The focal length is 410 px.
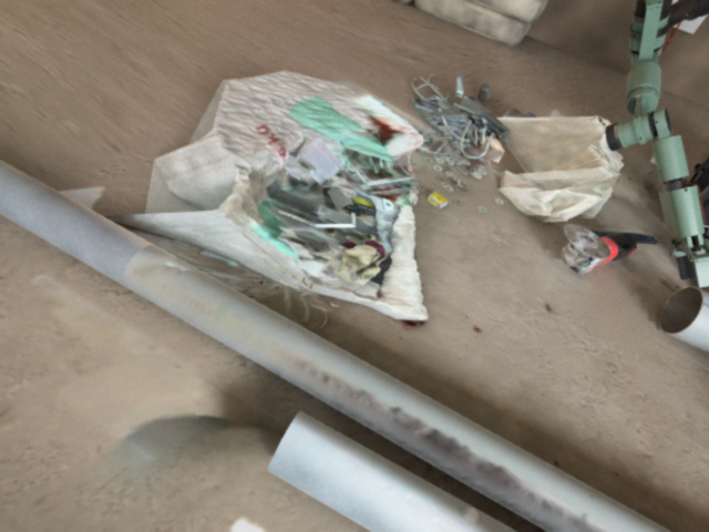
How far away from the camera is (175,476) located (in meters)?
0.491

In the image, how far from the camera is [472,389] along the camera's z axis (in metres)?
0.677

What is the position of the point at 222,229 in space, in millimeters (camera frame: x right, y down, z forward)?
(-229, -62, 708)

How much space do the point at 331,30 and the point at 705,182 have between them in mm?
1544

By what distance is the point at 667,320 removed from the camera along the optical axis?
921 millimetres

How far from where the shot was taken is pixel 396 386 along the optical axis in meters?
0.564

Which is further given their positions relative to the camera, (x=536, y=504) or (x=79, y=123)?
(x=79, y=123)

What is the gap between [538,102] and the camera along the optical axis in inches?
70.02

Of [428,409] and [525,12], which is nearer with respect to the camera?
[428,409]

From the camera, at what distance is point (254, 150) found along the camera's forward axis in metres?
0.804

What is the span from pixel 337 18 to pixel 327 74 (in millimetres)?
693

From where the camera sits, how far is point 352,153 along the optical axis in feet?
3.370

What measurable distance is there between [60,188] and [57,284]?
0.239 meters

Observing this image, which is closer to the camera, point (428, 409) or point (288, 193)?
point (428, 409)

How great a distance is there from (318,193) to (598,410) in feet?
2.264

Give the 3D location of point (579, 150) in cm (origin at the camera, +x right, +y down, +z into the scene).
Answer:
(62.7, -32.2, 113.6)

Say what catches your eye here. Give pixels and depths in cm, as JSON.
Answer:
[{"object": "angle grinder", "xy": [589, 252], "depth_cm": 87.5}, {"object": "long grey pipe", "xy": [368, 500], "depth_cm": 45.7}, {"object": "green plastic sheet", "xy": [328, 116], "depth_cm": 97.3}, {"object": "beige sack", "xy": [550, 163], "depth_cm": 123.2}]

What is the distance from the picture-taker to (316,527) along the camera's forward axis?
490 millimetres
